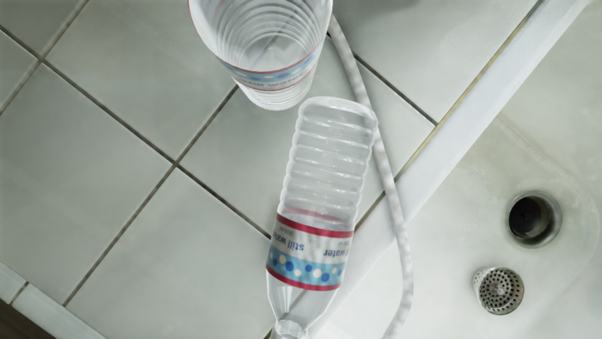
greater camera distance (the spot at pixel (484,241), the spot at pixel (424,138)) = The spot at pixel (484,241).
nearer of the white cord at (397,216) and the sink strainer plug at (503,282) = The white cord.
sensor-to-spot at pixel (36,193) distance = 26.7 cm.
